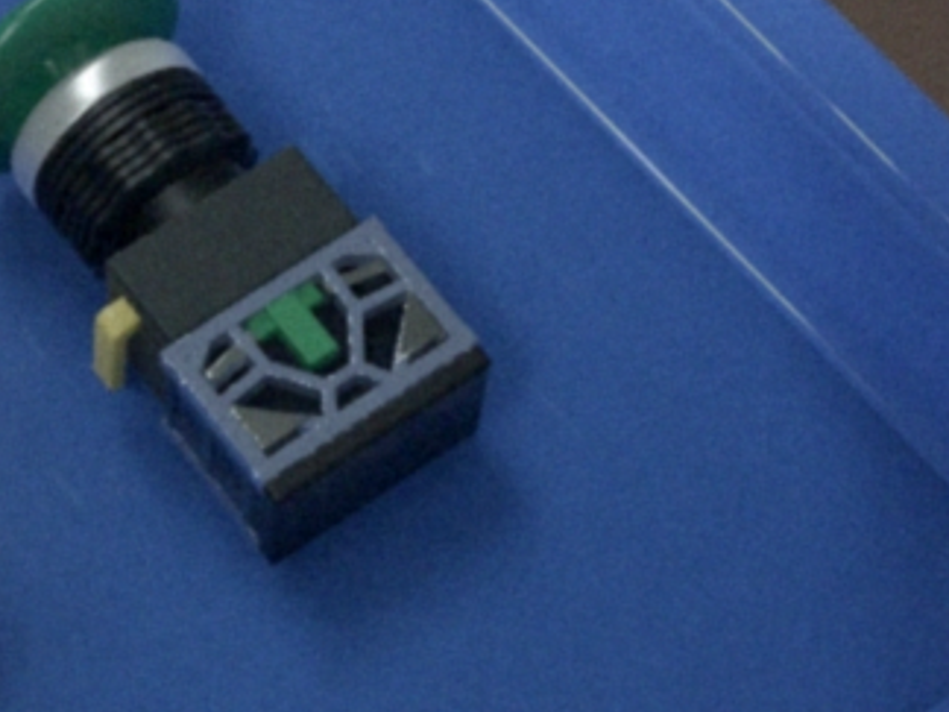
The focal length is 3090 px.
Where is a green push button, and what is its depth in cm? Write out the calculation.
Pixel: (130, 168)
Edges: (0, 20), (397, 483)
Size in pixels = √((397 - 0)² + (483 - 20)²) = 610 px
Actual size ≈ 8.1 cm
Depth = focal length · actual size / size in pixels = 3090 · 8.1 / 610 = 41.0 cm
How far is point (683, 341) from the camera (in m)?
0.427
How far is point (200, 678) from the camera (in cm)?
40.5
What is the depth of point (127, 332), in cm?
40.6
